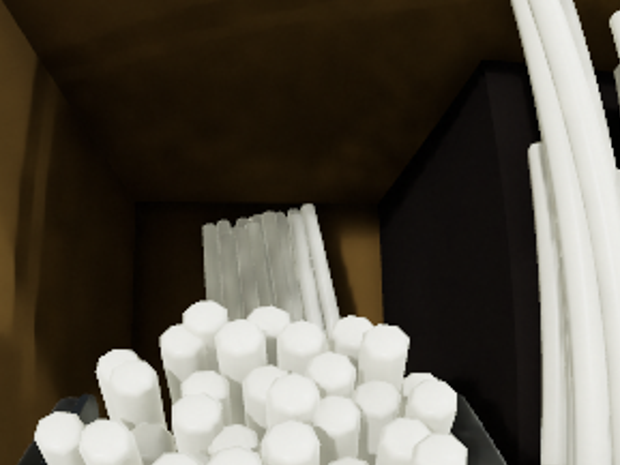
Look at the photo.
**Which is more close to camera, point (320,365) or point (48,373)? Return JSON.**
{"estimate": "point (320,365)"}

**From where this photo was taken, how far away is point (284,288) in inches? No need to be exact. Return JSON.**
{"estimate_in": 9}

**Let me know the depth of point (74,16). Answer in inches. No need to be exact. Return JSON.**
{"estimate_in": 5}

**depth from camera for point (556,196)
Answer in inches. No need to be exact. Return JSON.**
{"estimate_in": 4}

**distance from camera to point (432,264) in inches? No need to be exact. Return JSON.**
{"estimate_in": 8}

